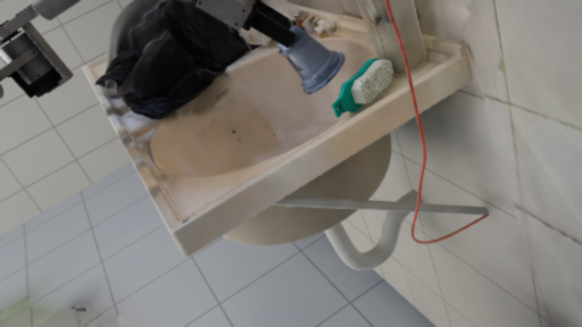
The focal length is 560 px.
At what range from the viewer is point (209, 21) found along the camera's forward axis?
126.2 cm

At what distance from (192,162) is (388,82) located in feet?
1.564

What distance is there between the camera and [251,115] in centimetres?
128.6

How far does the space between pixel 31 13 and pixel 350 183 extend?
60.6 cm

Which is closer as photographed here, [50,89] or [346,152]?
[346,152]

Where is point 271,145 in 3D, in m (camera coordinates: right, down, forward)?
(-0.046, -0.041, 1.305)

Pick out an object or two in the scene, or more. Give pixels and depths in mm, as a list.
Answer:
- blue-grey plastic cup [317, 74]: 1028 mm

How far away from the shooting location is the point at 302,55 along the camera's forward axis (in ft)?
3.341

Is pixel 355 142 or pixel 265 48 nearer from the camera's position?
pixel 355 142

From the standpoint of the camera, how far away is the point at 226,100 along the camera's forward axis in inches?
49.65

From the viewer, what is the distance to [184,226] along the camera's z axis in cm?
76.2

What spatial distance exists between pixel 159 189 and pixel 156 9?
0.551 metres

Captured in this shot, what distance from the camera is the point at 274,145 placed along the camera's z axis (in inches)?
51.39

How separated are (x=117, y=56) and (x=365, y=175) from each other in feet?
2.104

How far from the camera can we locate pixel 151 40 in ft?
3.972

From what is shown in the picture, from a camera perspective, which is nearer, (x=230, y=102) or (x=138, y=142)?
(x=138, y=142)

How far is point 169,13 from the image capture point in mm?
1241

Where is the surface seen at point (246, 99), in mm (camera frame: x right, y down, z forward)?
(-102, -146, 1276)
